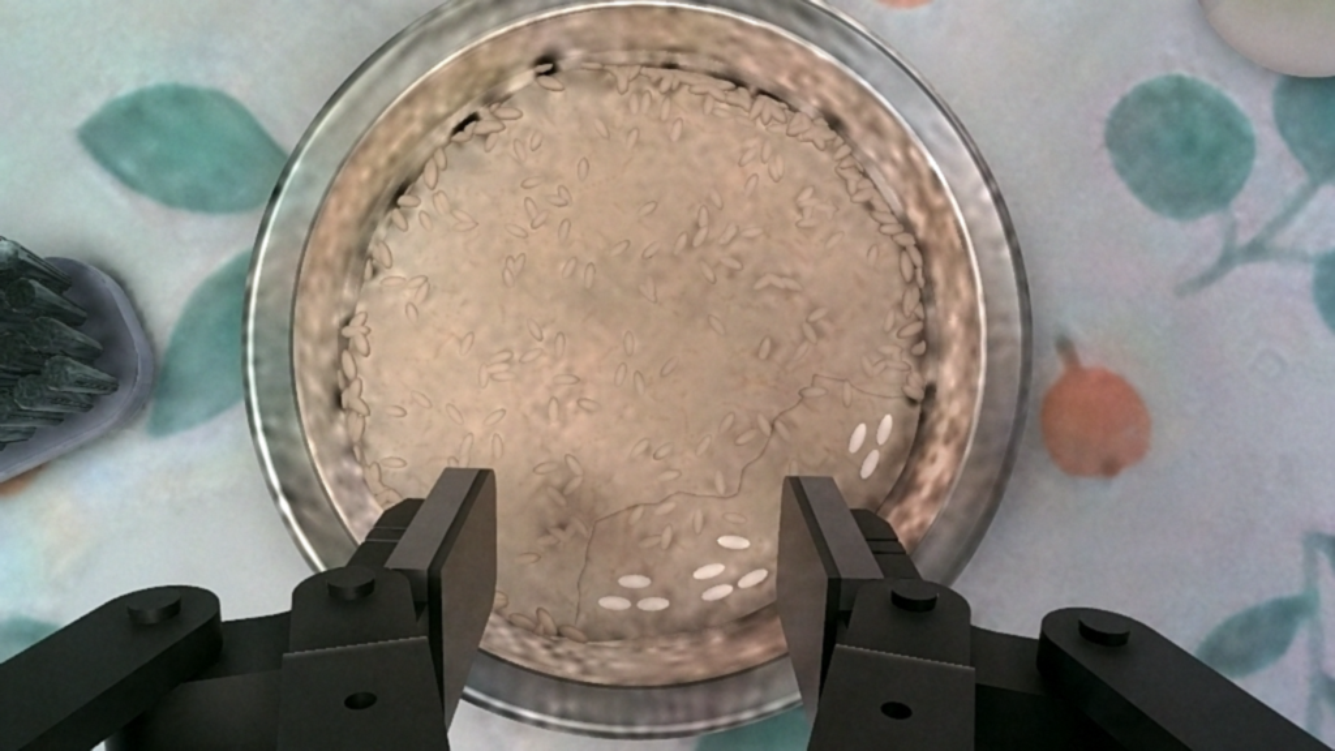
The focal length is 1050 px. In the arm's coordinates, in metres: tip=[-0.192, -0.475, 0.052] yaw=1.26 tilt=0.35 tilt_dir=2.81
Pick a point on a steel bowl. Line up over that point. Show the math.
Steel bowl: pixel (292, 348)
Going straight down, the gripper lands at: (637, 532)
Gap right in the image ≈ -0.059 m
Gap up in the image ≈ 0.030 m
Image right, in the arm's axes = (cos(yaw), sin(yaw)) = (cos(1.26), sin(1.26)) = (0.306, 0.952)
Image up, in the arm's axes = (-sin(yaw), cos(yaw)) = (-0.952, 0.306)
Move = gap right × image right + gap up × image up = -0.059 × (0.306, 0.952) + 0.030 × (-0.952, 0.306) = (-0.047, -0.047) m
New position = tip + move = (-0.192, -0.475) + (-0.047, -0.047) = (-0.239, -0.522) m
Distance to move = √((-0.047)² + (-0.047)²) = 0.066 m
Lined up to begin with (within 0.02 m)? 0.066 ≥ 0.02, so no
